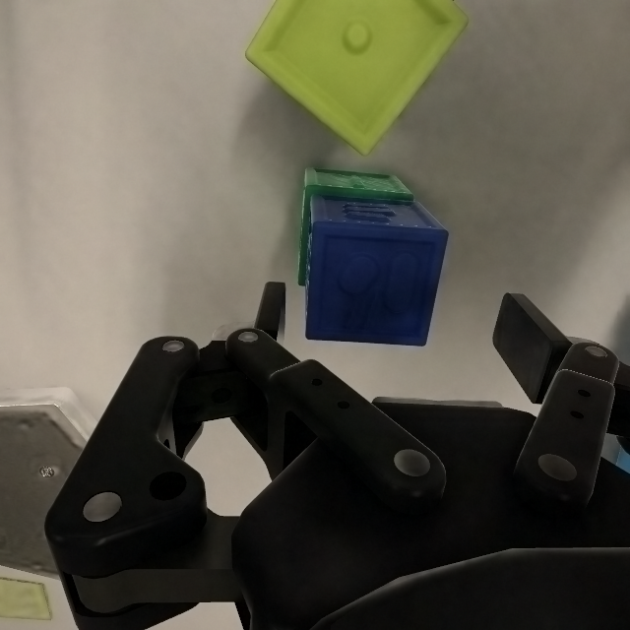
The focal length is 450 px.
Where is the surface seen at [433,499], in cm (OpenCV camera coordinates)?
(1.9, 2.9, 7.2)

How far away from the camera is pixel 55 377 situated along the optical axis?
1.085 ft

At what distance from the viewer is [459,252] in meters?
0.29

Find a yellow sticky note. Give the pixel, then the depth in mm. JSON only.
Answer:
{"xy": [18, 597], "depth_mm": 443}

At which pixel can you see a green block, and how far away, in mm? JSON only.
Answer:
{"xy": [330, 178], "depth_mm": 248}

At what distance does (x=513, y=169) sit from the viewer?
270mm

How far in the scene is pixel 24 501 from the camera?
1.179ft

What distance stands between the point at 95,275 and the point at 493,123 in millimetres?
261

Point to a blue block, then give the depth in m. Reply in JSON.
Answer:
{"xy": [388, 242], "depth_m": 0.179}

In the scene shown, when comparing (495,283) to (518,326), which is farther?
(495,283)

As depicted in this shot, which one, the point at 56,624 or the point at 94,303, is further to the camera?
the point at 56,624

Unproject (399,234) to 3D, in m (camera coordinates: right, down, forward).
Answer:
(0.033, -0.031, 0.177)

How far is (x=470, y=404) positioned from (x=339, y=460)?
1.42 inches

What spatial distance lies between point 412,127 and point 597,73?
0.10 meters

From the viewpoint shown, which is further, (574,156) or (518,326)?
(574,156)

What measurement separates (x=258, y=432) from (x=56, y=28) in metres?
0.24

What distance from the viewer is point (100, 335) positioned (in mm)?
316

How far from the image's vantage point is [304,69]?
15.3cm

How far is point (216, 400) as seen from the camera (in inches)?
4.61

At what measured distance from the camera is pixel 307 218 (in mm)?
227
